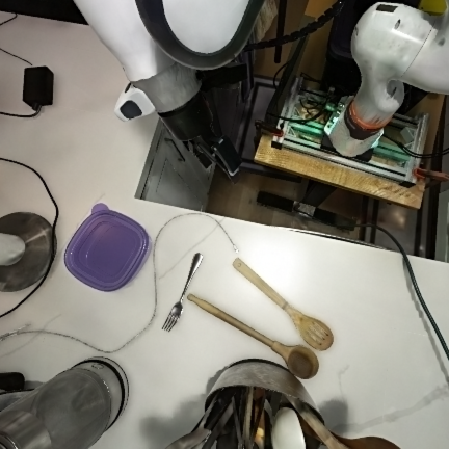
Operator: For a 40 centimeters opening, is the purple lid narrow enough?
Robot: Yes
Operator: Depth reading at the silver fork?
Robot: 57.2 centimeters
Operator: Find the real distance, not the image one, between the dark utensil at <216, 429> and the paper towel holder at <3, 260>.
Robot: 59.2 centimeters
